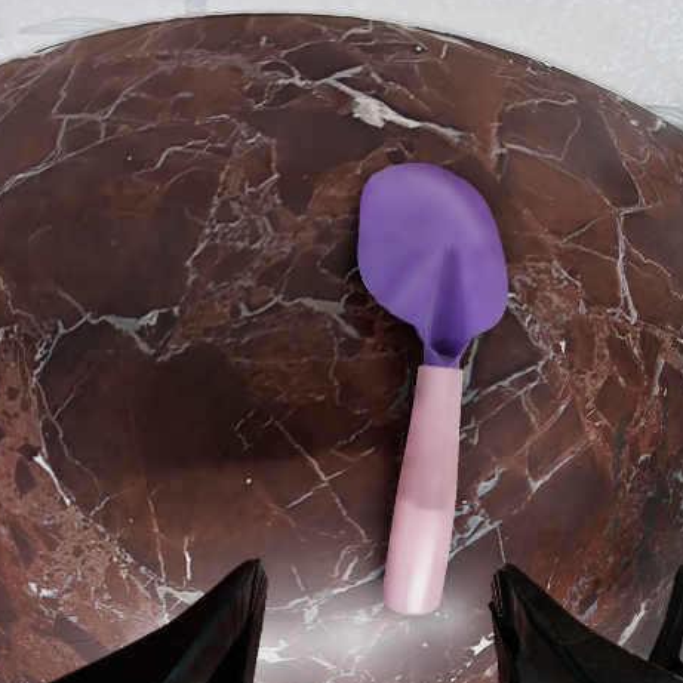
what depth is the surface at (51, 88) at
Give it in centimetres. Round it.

16 centimetres

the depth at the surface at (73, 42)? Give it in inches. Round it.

7 inches

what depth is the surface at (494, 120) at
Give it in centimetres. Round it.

20 centimetres

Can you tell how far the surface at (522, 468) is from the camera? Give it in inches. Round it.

6 inches

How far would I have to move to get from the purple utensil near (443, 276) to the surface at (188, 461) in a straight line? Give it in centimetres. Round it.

13 centimetres

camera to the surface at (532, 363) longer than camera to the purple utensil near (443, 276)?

yes

